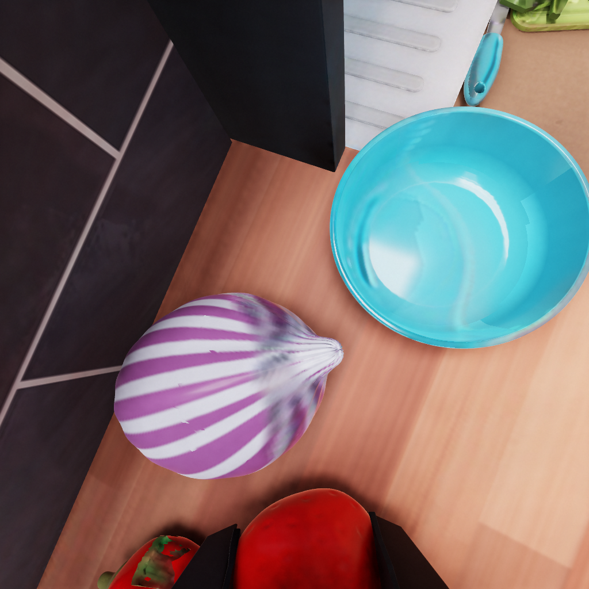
need distance the blue bowl at <448, 264> to pixel <24, 377>
Give it in centimetres. Just the number.
13.7
is pixel <417, 567> more distant from the lens than pixel <398, 302>
nope
does pixel <94, 339> sit closer to the lens than pixel <561, 23> does
yep
Okay, pixel <24, 377> versus pixel <389, 347>: which one's closer to the camera?
pixel <24, 377>
I'd like the distance from the camera to the blue bowl at <448, 264>. Give it in centimetres. Just the number.
11.2
Estimate, in the real 3D scene, the distance from pixel <417, 567> to pixel <94, 339>. Give it in centimetres. Just the number.
11.3
What's the depth to pixel <421, 428>? Give it in centimetres. Just the number.
10.9
